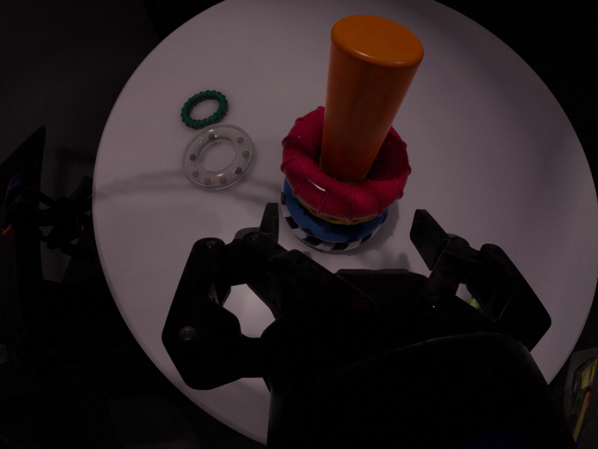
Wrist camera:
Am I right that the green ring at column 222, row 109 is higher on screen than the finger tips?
Yes.
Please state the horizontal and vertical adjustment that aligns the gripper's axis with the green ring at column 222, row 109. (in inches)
It's 4.9 inches to the left and 2.2 inches up in the gripper's frame.
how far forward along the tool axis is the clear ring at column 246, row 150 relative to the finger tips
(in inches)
The clear ring at column 246, row 150: 4.5 inches.
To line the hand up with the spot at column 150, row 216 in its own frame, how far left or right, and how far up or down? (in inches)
To center the spot at column 150, row 216 on the tool axis, the gripper moves 7.8 inches to the left and 1.8 inches down.
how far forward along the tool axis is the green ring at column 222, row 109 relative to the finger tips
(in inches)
The green ring at column 222, row 109: 6.8 inches.
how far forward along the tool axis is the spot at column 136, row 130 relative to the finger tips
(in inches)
The spot at column 136, row 130: 6.9 inches.
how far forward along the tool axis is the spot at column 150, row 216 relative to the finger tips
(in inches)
The spot at column 150, row 216: 3.3 inches.
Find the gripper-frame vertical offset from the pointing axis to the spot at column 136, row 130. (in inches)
The TCP, moving up or down in the tool frame to center on the spot at column 136, row 130, needs to go 1.6 inches up.
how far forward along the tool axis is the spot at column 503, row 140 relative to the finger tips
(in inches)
The spot at column 503, row 140: 6.8 inches.
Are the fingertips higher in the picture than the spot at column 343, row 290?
Yes.
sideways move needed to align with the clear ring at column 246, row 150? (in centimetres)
About 8.5 centimetres to the left.
